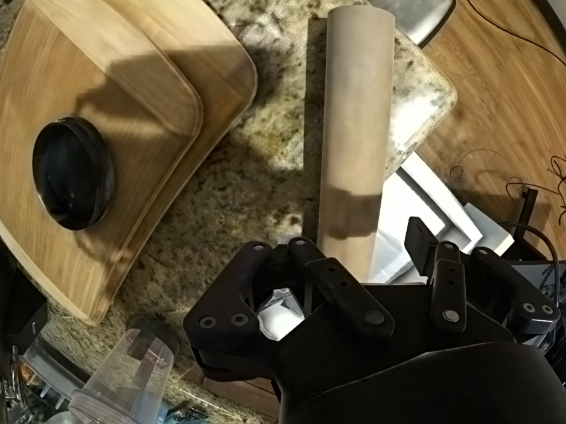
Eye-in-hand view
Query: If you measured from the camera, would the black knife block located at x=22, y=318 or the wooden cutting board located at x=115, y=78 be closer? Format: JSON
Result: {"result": "wooden cutting board"}
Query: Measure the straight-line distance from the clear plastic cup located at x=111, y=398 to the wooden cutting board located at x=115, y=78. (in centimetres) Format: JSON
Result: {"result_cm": 28.3}
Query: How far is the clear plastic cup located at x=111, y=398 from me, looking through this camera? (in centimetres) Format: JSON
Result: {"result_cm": 18.1}
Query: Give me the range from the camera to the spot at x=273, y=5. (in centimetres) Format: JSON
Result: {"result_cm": 16.4}
